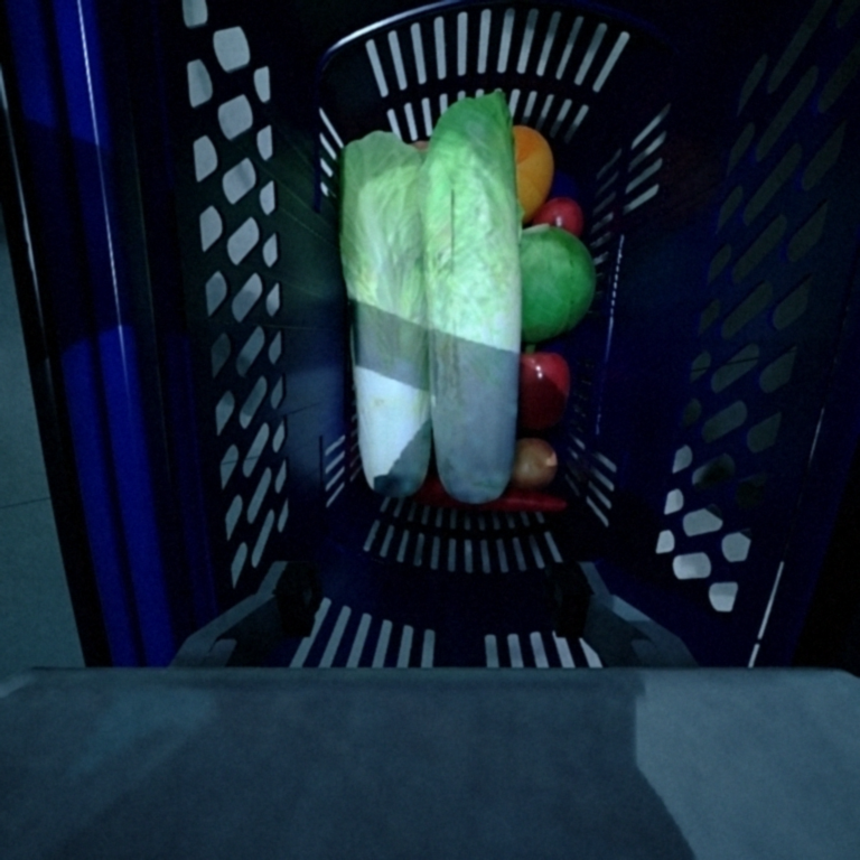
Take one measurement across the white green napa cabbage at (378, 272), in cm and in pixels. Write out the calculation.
Actual size ≈ 29.2 cm
Edges: (376, 131), (383, 495)
Size in pixels = √((383 - 376)² + (495 - 131)²) = 364 px
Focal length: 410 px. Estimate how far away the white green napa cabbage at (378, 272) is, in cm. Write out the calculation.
Distance = focal length · actual size / size in pixels = 410 · 29.2 / 364 = 32.9 cm
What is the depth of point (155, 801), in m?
0.067
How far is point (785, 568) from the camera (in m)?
0.168
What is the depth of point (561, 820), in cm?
6.5
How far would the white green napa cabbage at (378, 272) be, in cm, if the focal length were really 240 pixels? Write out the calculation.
Distance = focal length · actual size / size in pixels = 240 · 29.2 / 364 = 19.3 cm
